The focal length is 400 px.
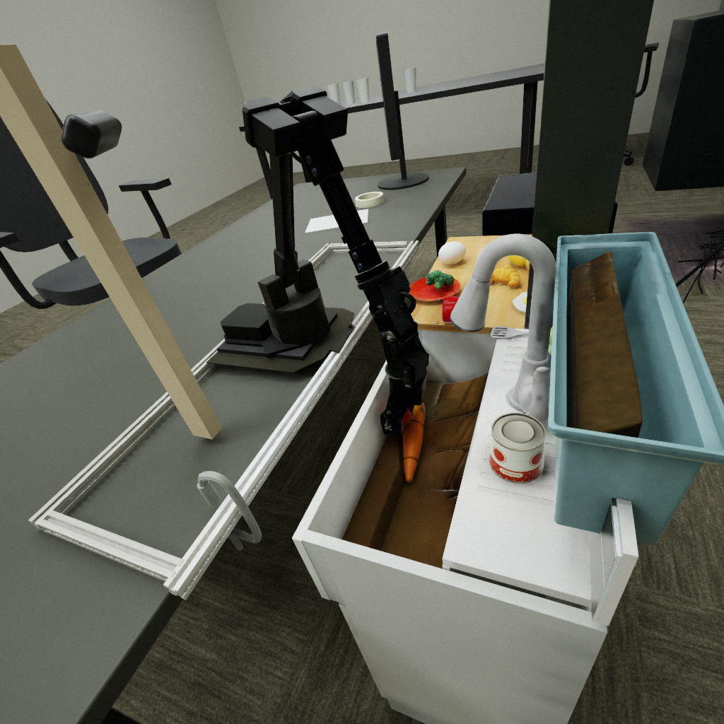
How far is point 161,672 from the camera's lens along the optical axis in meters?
0.831

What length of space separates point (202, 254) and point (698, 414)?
1315mm

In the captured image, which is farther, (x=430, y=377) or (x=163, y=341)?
(x=430, y=377)

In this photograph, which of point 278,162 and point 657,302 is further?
point 278,162

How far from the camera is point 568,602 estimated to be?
1.447 feet

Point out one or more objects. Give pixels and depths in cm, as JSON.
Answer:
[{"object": "orange carrot", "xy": [412, 454], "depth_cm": 57.1}, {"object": "grey faucet spout", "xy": [538, 340], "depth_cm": 42.8}]

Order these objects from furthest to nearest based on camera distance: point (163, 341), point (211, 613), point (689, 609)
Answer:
point (211, 613)
point (689, 609)
point (163, 341)

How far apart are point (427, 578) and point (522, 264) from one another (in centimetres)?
59.7

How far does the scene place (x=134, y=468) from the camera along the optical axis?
564 millimetres

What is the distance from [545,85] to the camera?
0.426m

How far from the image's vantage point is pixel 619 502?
268mm

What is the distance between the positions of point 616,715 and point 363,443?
0.638m

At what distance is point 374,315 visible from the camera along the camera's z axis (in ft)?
1.635

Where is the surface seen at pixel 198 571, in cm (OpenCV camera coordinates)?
(-16.9, 21.6, 41.8)

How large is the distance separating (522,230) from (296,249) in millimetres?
655

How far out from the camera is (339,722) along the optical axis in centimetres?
71.8

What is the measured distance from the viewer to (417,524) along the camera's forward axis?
0.493 meters

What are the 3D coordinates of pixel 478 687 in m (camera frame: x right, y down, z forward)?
(0.139, 0.389, 0.483)
